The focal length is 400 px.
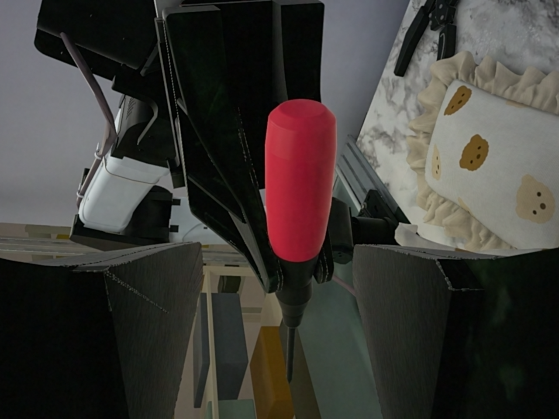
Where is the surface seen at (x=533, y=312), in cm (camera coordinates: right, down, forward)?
(2.6, 1.1, 4.0)

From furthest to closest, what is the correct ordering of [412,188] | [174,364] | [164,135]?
1. [412,188]
2. [164,135]
3. [174,364]

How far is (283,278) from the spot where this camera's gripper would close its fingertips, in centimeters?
6.7

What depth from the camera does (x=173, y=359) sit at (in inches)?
3.46

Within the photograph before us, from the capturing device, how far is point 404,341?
0.07 meters

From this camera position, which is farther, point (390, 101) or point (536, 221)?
point (390, 101)

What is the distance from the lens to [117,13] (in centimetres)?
22.4

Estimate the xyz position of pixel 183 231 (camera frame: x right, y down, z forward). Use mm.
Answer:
(-127, 30, 523)

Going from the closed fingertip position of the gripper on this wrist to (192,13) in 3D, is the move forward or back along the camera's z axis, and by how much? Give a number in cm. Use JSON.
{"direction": "forward", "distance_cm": 4.8}

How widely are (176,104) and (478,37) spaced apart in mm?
465

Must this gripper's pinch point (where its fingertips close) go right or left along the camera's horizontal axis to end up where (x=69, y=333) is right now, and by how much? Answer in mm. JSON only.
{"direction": "left", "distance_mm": 26}

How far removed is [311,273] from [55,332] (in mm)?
133

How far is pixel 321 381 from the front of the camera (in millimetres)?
878

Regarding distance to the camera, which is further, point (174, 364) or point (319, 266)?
point (319, 266)

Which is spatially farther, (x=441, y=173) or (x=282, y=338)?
(x=282, y=338)

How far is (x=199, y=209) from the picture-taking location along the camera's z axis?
0.22 m

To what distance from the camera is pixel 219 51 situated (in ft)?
0.55

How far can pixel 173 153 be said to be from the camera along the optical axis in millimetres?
324

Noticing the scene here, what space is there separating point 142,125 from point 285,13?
0.17m

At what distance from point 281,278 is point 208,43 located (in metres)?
0.10

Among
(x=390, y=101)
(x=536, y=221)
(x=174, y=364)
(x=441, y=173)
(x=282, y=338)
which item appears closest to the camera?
(x=174, y=364)

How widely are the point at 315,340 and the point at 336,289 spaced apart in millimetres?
167

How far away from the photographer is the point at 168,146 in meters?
0.32

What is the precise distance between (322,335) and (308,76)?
0.79 metres

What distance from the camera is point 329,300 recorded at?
2.852ft

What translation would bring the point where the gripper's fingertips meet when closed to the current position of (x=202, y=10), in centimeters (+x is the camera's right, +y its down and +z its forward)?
(-3.0, -9.0, 5.0)

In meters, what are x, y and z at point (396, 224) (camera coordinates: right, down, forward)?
(0.182, 0.024, 0.614)
